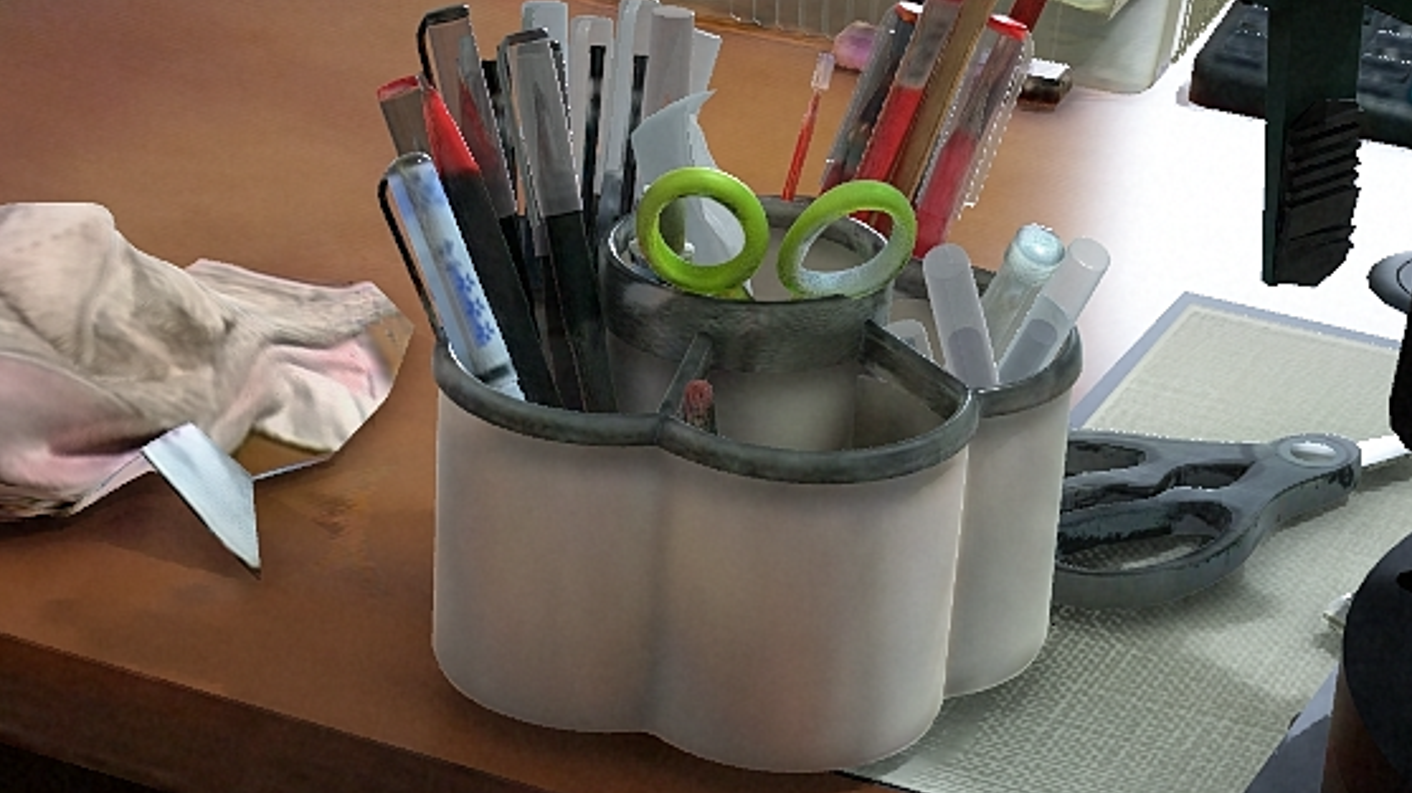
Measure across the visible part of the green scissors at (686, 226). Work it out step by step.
Physical span ≈ 3.1 cm
Opposite edges: (636, 214), (767, 246)
Span in pixels = sqrt((767 - 636)^2 + (246 - 214)^2) = 135 px
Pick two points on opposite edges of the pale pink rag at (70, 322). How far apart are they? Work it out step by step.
Physical span ≈ 8.6 cm
Opposite edges: (16, 521), (103, 205)
Span in pixels = sqrt((103 - 16)^2 + (521 - 205)^2) = 328 px
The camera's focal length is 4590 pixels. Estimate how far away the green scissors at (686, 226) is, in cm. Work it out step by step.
Depth = focal length * physical span / span in pixels = 4590 * 3.1 / 135 = 105.4 cm
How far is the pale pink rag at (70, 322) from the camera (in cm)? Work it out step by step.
Depth = focal length * physical span / span in pixels = 4590 * 8.6 / 328 = 120.3 cm
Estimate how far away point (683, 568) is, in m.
1.04
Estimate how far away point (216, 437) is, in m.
1.17
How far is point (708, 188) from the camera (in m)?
1.03
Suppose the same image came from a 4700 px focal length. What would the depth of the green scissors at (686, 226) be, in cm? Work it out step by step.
Depth = focal length * physical span / span in pixels = 4700 * 3.1 / 135 = 107.9 cm
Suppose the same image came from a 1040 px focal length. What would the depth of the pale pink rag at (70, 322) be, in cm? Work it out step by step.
Depth = focal length * physical span / span in pixels = 1040 * 8.6 / 328 = 27.3 cm
